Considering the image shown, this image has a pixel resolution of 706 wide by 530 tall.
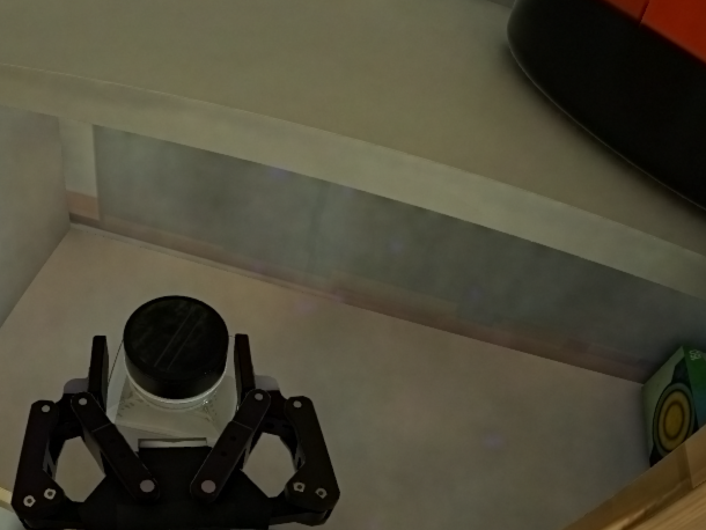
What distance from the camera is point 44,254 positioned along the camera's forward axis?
18.83 inches

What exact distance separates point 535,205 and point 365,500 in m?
0.31

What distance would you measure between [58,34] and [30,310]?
34.3 centimetres

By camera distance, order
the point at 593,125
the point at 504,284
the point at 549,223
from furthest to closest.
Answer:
the point at 504,284
the point at 593,125
the point at 549,223

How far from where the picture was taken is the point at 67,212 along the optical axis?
1.665ft

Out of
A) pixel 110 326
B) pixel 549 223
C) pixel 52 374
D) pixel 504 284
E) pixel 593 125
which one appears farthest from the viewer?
pixel 504 284

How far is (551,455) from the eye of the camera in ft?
1.57

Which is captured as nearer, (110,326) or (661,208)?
(661,208)

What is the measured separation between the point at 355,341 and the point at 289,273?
3.51 inches

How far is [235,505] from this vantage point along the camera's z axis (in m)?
0.22

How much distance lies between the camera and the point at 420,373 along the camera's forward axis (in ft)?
1.67

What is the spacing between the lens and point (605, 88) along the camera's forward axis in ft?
0.64

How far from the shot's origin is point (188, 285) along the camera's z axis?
1.679ft

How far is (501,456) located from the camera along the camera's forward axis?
46.5 cm

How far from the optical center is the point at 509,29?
25.0 cm

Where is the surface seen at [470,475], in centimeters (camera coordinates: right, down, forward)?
(10.2, 17.4, 44.5)

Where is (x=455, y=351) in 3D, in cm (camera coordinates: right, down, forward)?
(10.0, 8.3, 53.8)

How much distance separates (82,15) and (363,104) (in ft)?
0.40

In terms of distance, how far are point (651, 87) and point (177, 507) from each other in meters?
0.25

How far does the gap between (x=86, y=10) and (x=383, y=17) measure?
5.44 inches

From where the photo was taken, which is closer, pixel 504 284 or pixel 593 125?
pixel 593 125

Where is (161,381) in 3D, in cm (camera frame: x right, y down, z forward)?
(-9.1, 5.6, 25.5)
